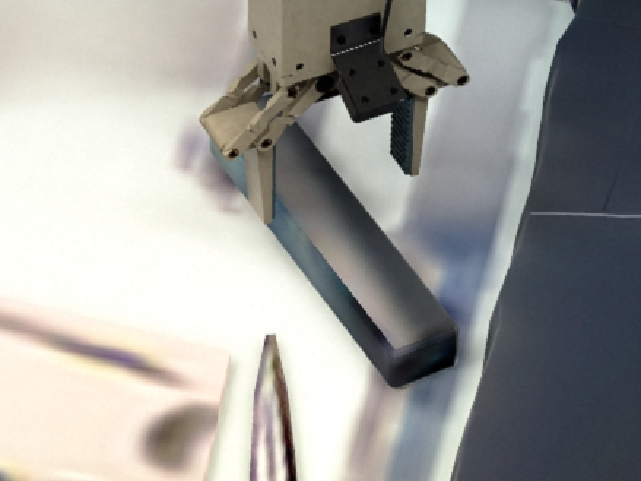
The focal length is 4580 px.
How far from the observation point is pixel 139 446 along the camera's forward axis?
2344mm

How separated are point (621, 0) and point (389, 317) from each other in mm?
283

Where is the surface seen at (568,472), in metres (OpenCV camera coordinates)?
(0.125, 0.117, 2.320)

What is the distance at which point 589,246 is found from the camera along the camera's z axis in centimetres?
243.5

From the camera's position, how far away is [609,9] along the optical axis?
2563 mm

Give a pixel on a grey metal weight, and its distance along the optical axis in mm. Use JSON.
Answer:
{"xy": [321, 203], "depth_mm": 2443}

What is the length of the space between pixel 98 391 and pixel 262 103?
215mm

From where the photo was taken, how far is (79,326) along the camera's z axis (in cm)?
240.4

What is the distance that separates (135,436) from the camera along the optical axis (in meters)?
2.349

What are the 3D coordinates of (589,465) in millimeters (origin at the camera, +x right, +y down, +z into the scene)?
(136, 114, 2324)

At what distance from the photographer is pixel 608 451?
7.649 ft

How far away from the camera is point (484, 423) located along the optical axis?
7.690 feet

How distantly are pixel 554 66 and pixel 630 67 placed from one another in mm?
42

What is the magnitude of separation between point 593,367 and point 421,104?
16.2 centimetres

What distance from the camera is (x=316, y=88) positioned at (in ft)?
7.610
